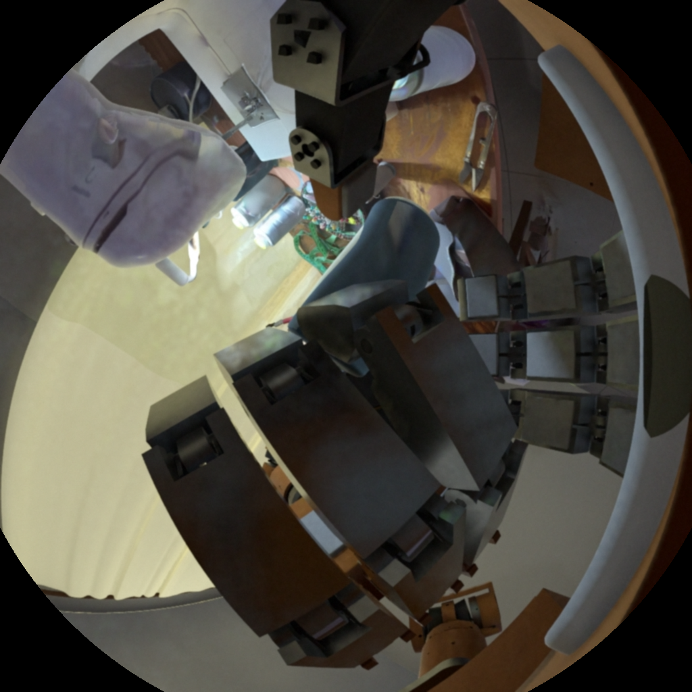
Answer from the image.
Checking: how far is the grey thread cone near column 242, row 209 from my camera right now, in cm? A rough figure will do. Don't use digits.
Forty-one centimetres.
distance the spot at pixel column 546, row 290 and the green tape measure near column 324, row 247
(Unit: cm) A rough figure will do. Don't use digits.
Forty-nine centimetres.
What is the distance between the camera and the dark short cylinder near column 179, row 94, in cm? A rough figure will do. Don't use digits.
Twenty-two centimetres.
